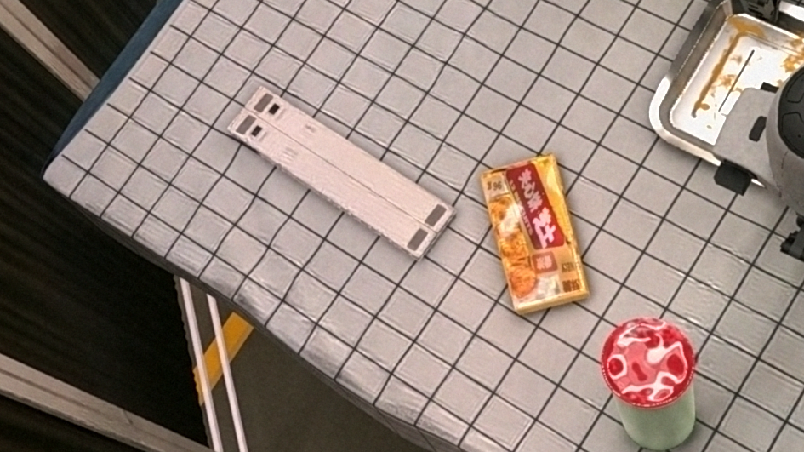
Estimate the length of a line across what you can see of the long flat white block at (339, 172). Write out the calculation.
Actual span: about 6.4 cm
Edges: (323, 197), (357, 146)
Span in the image = sqrt((357 - 323)^2 + (197 - 146)^2) = 61 px
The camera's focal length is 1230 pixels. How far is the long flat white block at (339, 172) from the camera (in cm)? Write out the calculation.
Depth = focal length * actual span / span in the image = 1230 * 6.4 / 61 = 129.0 cm
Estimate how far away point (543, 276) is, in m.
1.18
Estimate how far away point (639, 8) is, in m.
1.28
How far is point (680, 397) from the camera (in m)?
0.95
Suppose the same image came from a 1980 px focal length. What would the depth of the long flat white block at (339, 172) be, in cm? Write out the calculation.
Depth = focal length * actual span / span in the image = 1980 * 6.4 / 61 = 207.7 cm
